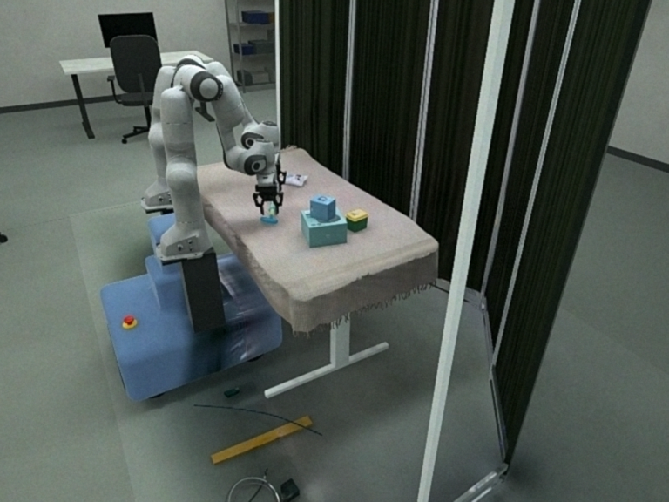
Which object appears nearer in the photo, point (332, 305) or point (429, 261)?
point (332, 305)

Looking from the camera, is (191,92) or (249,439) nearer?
(191,92)

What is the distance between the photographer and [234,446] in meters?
2.011

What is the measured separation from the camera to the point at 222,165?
282.1 centimetres

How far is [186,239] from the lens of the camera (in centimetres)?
190.9

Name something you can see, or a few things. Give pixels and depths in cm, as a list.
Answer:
- small blue box [322,206]: 197.8 cm
- large teal box [338,224]: 198.8 cm
- yellow bar [271,436]: 205.6 cm

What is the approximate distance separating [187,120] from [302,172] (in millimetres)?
1064

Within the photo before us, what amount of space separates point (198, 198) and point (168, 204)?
535mm

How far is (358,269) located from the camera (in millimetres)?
1875

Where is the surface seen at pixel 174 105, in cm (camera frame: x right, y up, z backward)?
(-55.0, 49.9, -166.8)

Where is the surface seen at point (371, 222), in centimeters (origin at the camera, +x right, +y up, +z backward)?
(16.9, 12.9, -220.8)

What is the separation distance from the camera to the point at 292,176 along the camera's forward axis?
8.492 feet

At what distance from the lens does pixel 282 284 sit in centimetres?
178.5

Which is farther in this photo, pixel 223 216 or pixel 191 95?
pixel 223 216

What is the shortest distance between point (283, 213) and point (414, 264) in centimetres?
68.2

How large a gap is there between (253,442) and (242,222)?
0.949 metres

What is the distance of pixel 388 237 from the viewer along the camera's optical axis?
209.0cm

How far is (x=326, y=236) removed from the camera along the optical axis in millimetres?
2002
